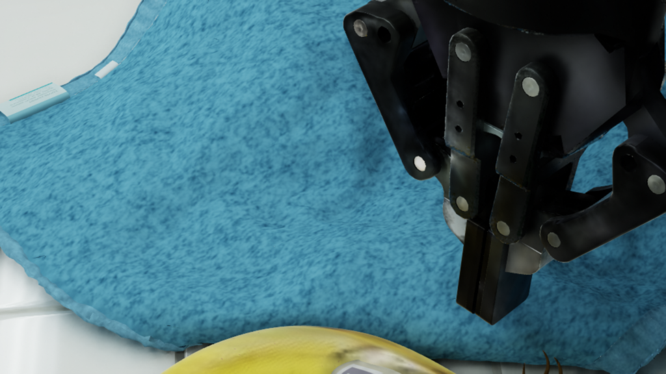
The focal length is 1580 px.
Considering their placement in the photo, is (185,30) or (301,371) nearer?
(301,371)

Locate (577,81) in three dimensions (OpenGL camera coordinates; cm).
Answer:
(6.9, 3.0, -44.8)

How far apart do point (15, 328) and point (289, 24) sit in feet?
0.53

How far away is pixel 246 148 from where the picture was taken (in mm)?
606

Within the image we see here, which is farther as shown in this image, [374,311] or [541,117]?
[374,311]

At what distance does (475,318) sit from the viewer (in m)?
0.55

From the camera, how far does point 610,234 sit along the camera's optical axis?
46.2cm

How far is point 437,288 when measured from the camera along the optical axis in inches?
21.85

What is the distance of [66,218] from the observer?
592 millimetres

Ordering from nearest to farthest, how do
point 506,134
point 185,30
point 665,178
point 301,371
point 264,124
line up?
point 665,178 → point 506,134 → point 301,371 → point 264,124 → point 185,30

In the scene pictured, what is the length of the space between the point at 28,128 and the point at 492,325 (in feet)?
0.71

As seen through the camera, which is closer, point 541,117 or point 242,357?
point 541,117

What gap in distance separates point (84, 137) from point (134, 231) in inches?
2.16

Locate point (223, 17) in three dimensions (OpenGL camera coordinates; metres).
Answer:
(-0.045, 0.070, -0.649)

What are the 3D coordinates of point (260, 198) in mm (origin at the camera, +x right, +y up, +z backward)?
(-27, -4, -599)

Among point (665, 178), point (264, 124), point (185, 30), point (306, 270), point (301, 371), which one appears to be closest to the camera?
point (665, 178)

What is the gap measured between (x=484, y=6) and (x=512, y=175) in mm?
68

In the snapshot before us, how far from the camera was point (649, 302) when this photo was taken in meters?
0.56

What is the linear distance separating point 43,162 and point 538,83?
0.787 ft

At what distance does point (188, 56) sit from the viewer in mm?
640

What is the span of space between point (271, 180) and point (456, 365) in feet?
0.34

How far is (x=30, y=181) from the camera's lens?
2.006 feet

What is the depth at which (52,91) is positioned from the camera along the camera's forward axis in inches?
26.14
